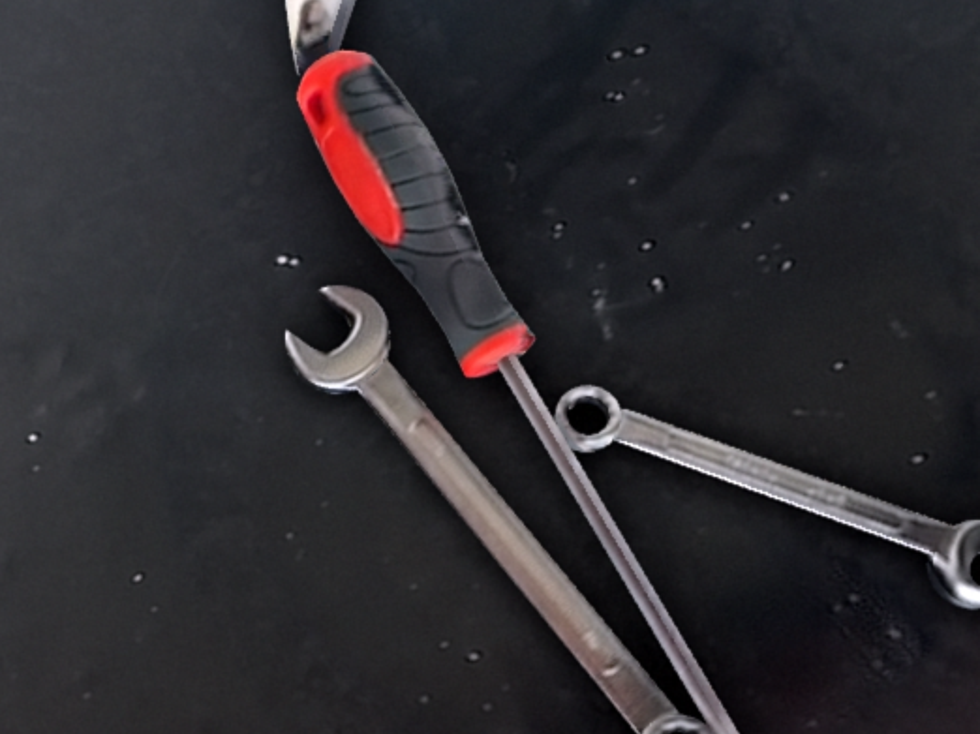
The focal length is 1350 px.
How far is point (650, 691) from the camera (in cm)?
39.1
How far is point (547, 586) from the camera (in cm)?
40.0
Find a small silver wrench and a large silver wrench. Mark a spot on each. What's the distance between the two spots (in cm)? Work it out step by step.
Small silver wrench: at (770, 477), depth ≈ 40.3 cm
Large silver wrench: at (438, 462), depth ≈ 41.1 cm
Offset in the image plane ≈ 9.9 cm
Depth offset = 41.1 - 40.3 = 0.8 cm
Distance = √(offset in the image plane² + depth offset²) = √(9.9² + 0.8²) = 9.9 cm
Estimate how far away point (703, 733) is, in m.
0.384
